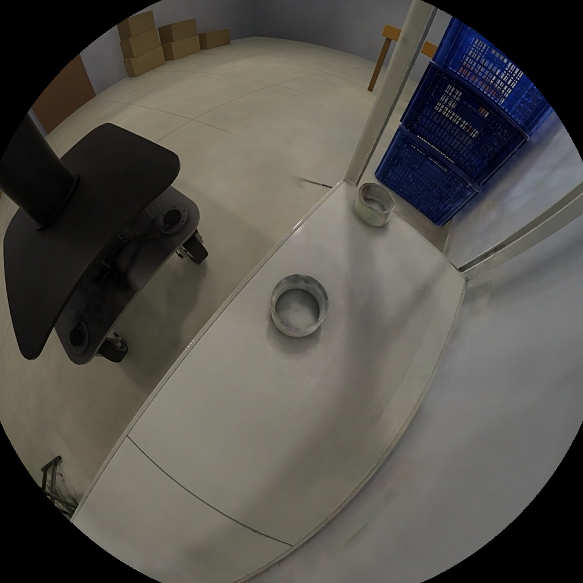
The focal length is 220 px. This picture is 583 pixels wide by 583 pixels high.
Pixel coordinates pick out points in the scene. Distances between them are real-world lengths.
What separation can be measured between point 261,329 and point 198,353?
111 mm

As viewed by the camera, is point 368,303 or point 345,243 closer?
point 368,303

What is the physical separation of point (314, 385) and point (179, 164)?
18.76 inches

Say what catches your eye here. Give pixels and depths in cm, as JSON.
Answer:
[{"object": "tape roll", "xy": [292, 331], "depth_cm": 30.6}]

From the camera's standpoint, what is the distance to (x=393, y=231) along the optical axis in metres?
0.43

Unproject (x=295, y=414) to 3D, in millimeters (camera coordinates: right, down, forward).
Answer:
(7, 192, 307)

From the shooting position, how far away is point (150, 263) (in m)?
0.46

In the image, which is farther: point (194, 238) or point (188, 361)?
point (194, 238)

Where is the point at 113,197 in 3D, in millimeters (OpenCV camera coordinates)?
(-358, -188, 311)

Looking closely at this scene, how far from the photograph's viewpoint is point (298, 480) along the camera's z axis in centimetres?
26.9

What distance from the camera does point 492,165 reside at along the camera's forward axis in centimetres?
46.3

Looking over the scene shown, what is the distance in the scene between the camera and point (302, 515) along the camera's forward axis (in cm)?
24.4

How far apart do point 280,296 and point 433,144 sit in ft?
2.77

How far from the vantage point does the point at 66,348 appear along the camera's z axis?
0.36m

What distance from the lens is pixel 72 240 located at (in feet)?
0.90

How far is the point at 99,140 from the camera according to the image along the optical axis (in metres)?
0.37

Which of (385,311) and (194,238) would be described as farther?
(194,238)

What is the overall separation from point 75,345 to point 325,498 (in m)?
0.66
